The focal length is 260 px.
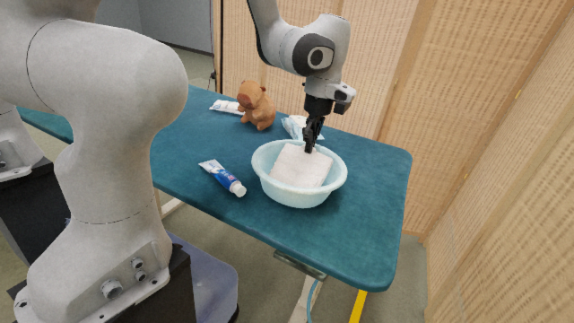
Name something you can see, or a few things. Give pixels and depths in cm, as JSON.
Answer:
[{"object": "toothpaste tube", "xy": [214, 168], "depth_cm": 74.1}, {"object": "brown plush toy", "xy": [261, 107], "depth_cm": 98.7}]

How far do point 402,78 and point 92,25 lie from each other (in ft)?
3.938

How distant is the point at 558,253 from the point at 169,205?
1726mm

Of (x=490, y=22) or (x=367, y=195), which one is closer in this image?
(x=367, y=195)

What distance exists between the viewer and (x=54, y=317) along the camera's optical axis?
1.139 feet

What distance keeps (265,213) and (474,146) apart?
3.926 ft

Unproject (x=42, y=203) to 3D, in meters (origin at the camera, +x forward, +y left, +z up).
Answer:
(0.701, 0.664, -0.113)

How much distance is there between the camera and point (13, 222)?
658 mm

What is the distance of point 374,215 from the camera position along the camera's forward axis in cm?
68.6

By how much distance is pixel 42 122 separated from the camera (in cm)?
88.7

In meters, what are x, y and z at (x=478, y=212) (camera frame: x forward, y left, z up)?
(1.061, -0.788, -0.208)

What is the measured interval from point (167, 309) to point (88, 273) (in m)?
0.211

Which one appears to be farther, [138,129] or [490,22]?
[490,22]

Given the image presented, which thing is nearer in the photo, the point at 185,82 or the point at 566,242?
the point at 185,82

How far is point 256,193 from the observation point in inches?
27.72

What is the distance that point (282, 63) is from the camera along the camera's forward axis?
1.851 ft

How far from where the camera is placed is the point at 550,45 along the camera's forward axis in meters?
1.009

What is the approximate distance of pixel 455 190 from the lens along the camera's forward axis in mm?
1426
